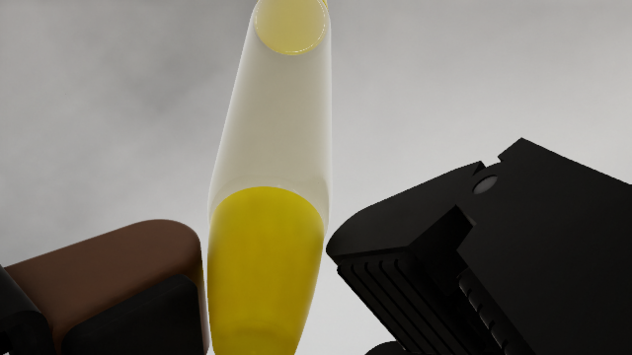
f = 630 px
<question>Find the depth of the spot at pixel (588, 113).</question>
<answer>Close to 26.0 centimeters.</answer>
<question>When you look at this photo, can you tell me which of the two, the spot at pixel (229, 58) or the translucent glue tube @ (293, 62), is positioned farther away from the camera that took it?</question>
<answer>The more distant is the spot at pixel (229, 58).</answer>
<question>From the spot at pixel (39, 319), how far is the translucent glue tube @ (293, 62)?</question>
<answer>Around 8.1 centimeters, point to point.</answer>
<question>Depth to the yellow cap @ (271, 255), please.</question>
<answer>About 9.9 centimeters from the camera.</answer>
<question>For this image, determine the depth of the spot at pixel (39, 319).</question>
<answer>Close to 8.4 centimeters.</answer>
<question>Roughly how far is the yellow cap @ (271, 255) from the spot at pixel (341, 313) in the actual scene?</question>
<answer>About 25.3 centimeters, straight-line.</answer>
